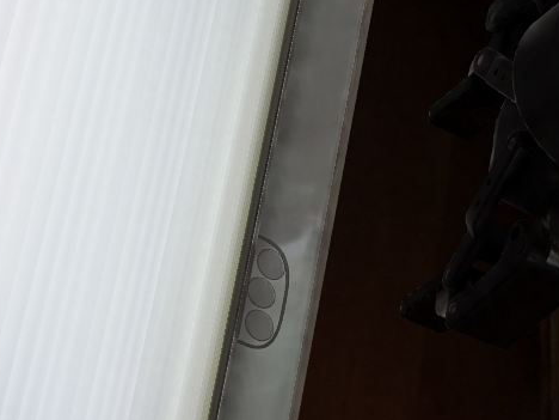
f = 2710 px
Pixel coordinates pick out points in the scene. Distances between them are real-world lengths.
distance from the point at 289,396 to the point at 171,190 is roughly 0.264 m
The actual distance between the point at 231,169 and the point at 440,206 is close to 1.086 m.
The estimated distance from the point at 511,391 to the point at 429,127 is 0.251 m.
